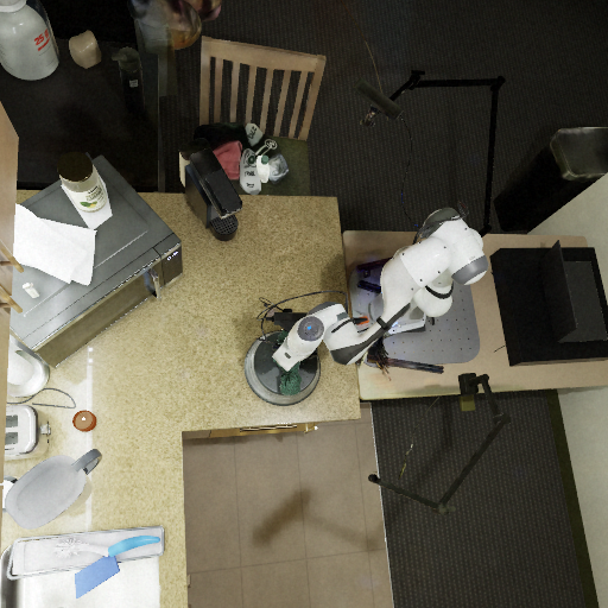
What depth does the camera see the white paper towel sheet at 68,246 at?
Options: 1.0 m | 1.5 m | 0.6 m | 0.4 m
1.5 m
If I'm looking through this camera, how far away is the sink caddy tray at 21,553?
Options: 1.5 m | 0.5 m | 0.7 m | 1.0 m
1.5 m
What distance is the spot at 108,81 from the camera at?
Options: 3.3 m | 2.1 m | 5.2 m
2.1 m
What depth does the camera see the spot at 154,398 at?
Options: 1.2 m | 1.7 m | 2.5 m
1.7 m
